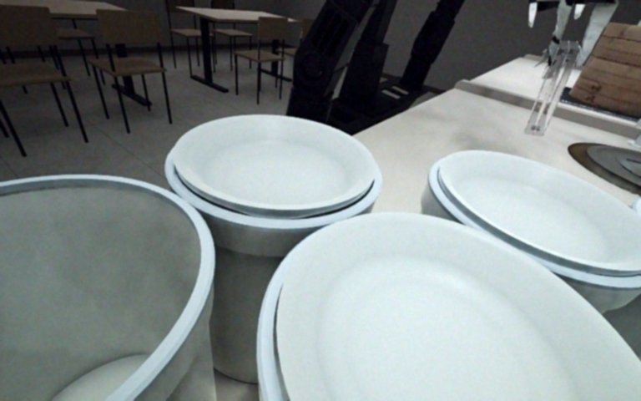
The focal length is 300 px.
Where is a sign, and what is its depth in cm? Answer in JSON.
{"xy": [552, 82], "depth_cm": 36.2}
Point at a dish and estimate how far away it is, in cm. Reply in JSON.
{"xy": [243, 179], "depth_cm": 15.8}
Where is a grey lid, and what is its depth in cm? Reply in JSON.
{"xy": [627, 160], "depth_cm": 62.4}
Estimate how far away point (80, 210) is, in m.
0.126
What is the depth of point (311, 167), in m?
0.178
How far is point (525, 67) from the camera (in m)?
1.715
